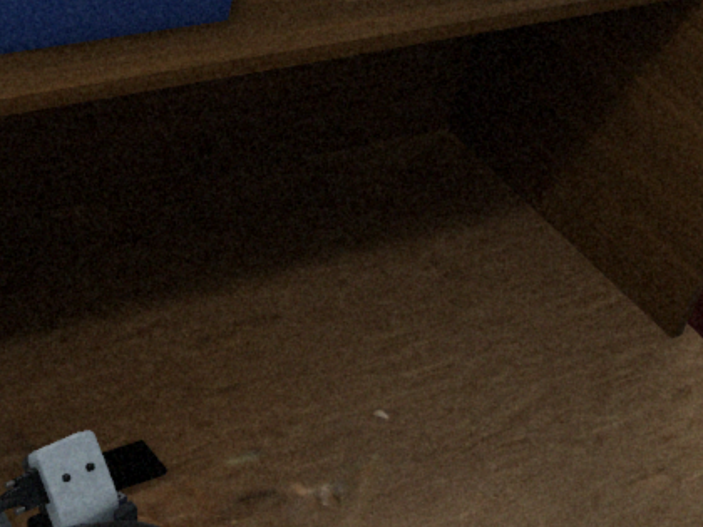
**distance camera point (32, 99)
Use a full sentence.**
From the lens, point (32, 99) is about 1.35 m away.

**distance camera point (623, 230)
Use a full sentence.**
From the lens, point (623, 230) is about 1.95 m away.

**distance camera point (208, 432)
Use a full sentence.**
From the lens, point (208, 432) is about 1.64 m away.

